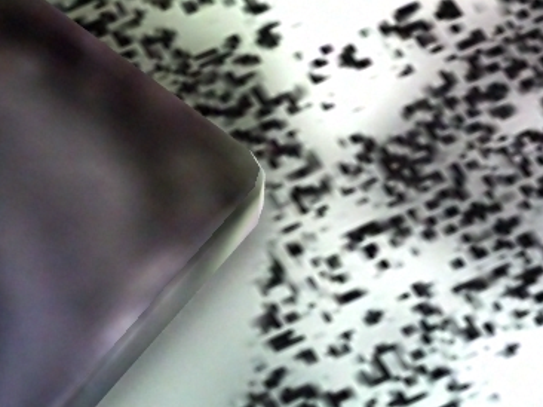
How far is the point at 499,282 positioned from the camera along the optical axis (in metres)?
1.035

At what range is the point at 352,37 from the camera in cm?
108.6

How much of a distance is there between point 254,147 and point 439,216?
0.215 ft

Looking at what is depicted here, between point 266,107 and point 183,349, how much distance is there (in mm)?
97

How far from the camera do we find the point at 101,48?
3.426ft

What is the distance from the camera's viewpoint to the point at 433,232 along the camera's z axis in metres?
1.044

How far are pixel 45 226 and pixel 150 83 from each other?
0.064 meters

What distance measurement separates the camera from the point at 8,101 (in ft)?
3.385

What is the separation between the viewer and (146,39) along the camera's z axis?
1.082 metres

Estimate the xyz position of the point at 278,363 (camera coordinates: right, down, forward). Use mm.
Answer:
(2, 50, 1016)

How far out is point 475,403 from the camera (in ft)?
3.315

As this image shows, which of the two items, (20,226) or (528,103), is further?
(528,103)

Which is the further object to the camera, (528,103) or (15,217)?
(528,103)

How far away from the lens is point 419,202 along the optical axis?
105.0 cm

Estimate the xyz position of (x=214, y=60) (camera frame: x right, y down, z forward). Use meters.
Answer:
(-0.019, -0.048, 1.079)

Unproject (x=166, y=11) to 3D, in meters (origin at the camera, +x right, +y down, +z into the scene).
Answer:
(-0.035, -0.065, 1.089)

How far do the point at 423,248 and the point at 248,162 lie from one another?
0.215 ft

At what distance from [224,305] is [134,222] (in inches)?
1.69

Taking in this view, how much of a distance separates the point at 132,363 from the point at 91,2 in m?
0.146

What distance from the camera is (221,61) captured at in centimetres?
107.8
